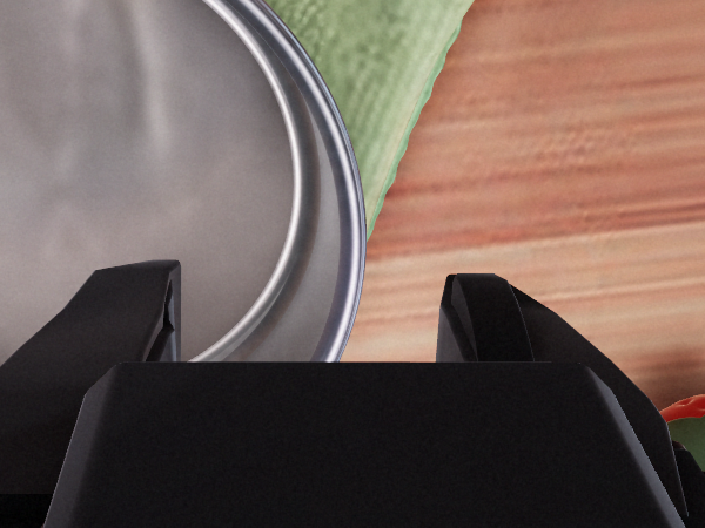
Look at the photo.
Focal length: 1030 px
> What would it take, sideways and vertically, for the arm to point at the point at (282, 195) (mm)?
left 3 millimetres / up 2 millimetres
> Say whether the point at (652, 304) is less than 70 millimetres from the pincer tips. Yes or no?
no
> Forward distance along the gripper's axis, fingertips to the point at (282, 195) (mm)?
approx. 49 millimetres
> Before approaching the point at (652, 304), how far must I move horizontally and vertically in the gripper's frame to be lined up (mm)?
right 66 millimetres / down 24 millimetres
